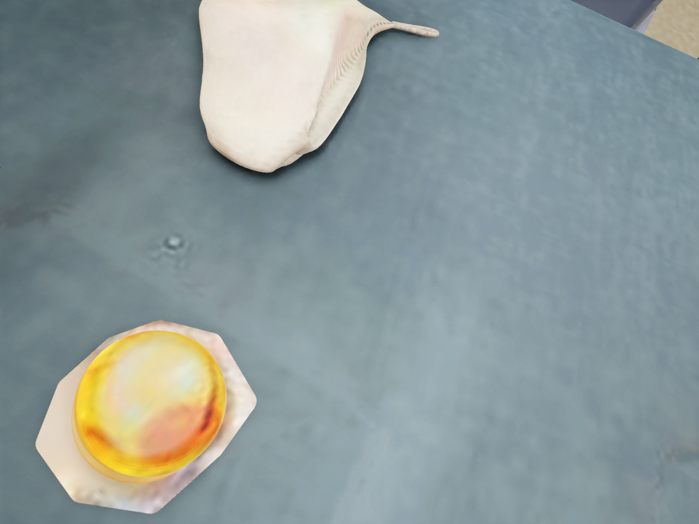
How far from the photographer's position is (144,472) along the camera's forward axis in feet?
0.787

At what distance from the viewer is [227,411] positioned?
0.955ft

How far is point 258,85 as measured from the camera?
0.339 m

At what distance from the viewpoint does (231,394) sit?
295 mm

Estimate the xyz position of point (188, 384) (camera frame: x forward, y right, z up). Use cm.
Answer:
(25.4, -7.2, -5.5)

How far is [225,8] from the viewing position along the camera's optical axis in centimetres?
36.8

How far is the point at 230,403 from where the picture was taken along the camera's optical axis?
11.53 inches

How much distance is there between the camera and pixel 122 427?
0.788ft

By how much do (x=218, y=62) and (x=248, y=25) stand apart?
0.035 metres

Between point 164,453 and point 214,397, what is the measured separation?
31 mm

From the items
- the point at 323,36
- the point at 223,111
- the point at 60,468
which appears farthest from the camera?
the point at 323,36

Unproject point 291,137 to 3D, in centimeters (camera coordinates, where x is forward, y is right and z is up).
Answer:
(33.3, -3.4, 7.3)

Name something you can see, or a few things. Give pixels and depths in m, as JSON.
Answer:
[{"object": "orange jelly", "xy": [188, 400], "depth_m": 0.251}, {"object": "pale cloth", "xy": [273, 83], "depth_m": 0.341}]

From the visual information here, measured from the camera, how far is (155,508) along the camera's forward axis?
10.45 inches

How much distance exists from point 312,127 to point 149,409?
19.9 cm

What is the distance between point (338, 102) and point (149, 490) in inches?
9.98

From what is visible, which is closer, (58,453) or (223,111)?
(58,453)

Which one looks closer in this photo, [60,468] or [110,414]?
[110,414]
